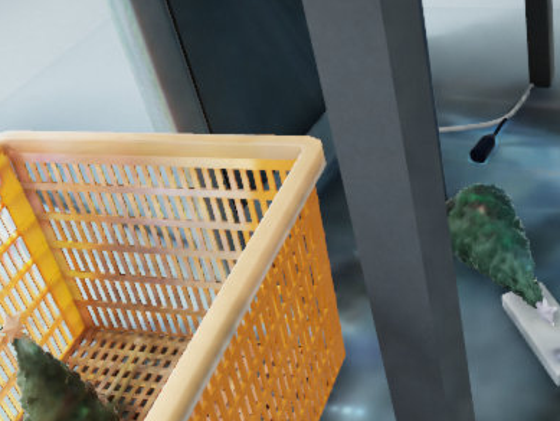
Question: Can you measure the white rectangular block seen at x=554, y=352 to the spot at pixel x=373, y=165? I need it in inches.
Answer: About 15.6 in

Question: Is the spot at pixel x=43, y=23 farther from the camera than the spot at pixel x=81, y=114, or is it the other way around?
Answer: The spot at pixel x=43, y=23

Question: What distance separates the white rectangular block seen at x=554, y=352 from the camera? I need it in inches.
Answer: About 35.0 in

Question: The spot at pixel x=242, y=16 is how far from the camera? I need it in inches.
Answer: About 42.1 in

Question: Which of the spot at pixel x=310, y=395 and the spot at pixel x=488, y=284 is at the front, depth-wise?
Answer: The spot at pixel x=310, y=395

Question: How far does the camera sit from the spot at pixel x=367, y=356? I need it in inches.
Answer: About 38.4 in

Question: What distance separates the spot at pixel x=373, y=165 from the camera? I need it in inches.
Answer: About 24.3 in

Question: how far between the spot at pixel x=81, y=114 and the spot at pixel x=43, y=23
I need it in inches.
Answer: About 21.9 in

